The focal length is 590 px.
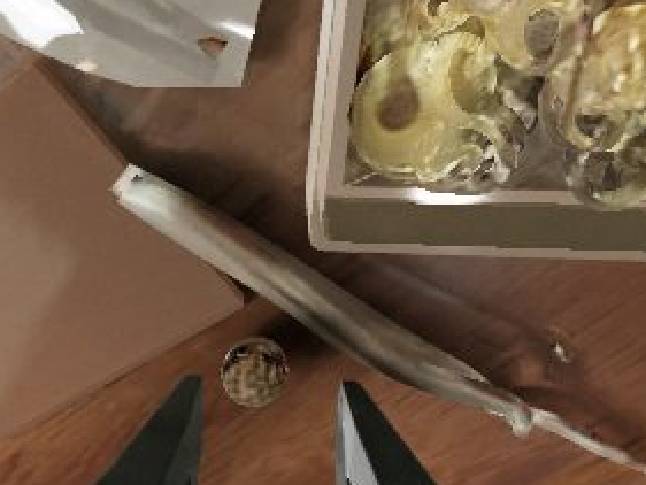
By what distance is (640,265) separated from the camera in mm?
113

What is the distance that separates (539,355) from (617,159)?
4.6 centimetres

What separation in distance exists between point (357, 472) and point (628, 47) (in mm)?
67

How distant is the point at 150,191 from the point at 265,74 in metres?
0.026

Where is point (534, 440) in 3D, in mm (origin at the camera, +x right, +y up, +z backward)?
(43, -40, -135)

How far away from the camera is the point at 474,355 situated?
12.2cm

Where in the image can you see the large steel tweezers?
(237,251)

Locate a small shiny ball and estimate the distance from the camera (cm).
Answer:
(265, 380), 10.7 cm

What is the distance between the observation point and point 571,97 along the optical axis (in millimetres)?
80

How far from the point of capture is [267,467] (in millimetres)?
136

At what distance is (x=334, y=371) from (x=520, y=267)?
41mm

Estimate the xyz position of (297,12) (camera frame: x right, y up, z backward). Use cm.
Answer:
(-0.4, 3.5, -8.5)

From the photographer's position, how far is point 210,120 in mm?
93

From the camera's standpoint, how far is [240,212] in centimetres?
10.2

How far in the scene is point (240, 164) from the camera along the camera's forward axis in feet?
0.320

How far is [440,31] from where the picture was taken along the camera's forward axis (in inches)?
3.16
